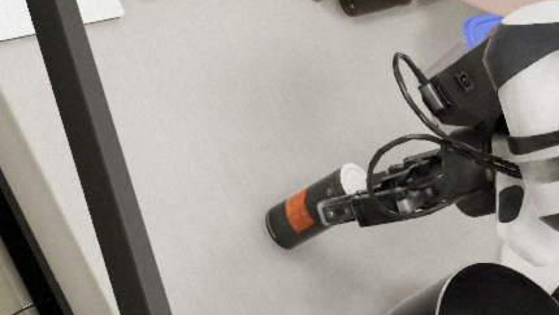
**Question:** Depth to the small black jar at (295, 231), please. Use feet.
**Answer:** 11.2 feet

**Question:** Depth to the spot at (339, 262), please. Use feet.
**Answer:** 11.4 feet

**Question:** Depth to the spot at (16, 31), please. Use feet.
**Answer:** 10.7 feet

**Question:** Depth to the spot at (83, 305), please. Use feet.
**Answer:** 10.6 feet

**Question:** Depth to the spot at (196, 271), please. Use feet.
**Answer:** 10.9 feet

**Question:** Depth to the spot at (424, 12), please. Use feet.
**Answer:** 12.3 feet

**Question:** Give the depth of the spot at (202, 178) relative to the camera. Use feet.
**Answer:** 11.1 feet

